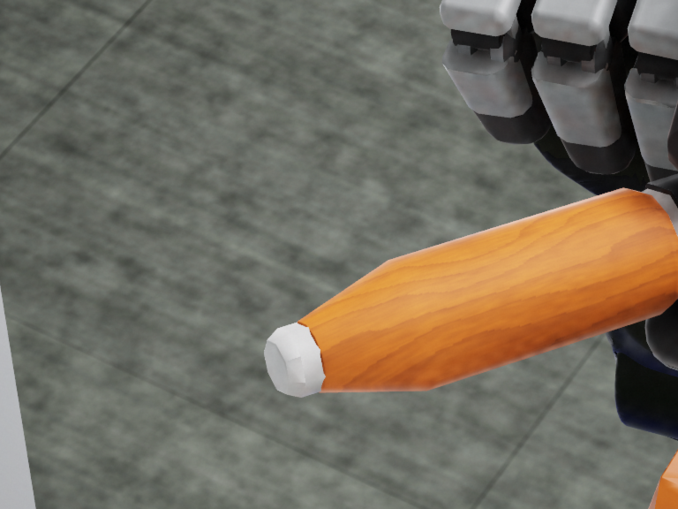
depth to the orange tapered cylinder at (434, 328):
0.66 metres
the spot at (512, 171) depth:
2.65 metres
the spot at (109, 358) z distance from camera:
2.53 metres
depth to the spot at (149, 307):
2.56 metres
depth reading for the spot at (170, 453):
2.46 metres
the spot at (106, 198) distance from lens:
2.64 metres
the spot at (573, 366) depth (from camera):
2.51 metres
depth at the spot at (220, 242):
2.61 metres
